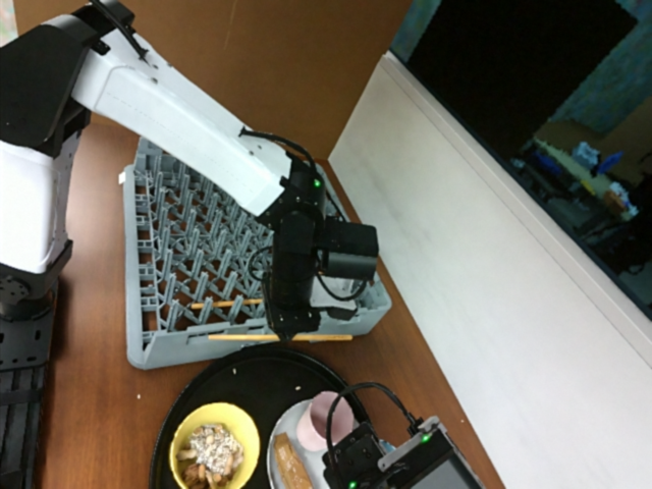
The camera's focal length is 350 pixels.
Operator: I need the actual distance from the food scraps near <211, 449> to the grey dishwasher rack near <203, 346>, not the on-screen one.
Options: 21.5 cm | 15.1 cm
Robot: 15.1 cm
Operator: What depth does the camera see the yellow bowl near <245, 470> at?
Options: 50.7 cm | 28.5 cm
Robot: 50.7 cm
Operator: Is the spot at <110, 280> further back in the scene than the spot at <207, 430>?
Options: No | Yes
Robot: Yes
